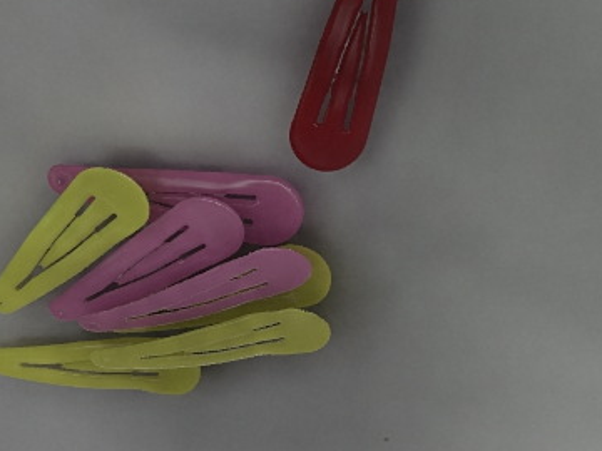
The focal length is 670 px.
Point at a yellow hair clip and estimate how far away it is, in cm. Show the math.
Location: (296, 328)
Edge pixels: (90, 356), (329, 326)
Apparent size = √((329 − 90)² + (356 − 326)²) = 241 px
Real size ≈ 4.4 cm
Distance from the camera = focal length × real size ÷ apparent size = 670 × 4.4 ÷ 241 = 12.2 cm
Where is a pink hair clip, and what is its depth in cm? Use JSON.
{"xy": [283, 274], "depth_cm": 11.6}
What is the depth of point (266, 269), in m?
0.114
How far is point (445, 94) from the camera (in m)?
0.113
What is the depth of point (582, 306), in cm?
13.1
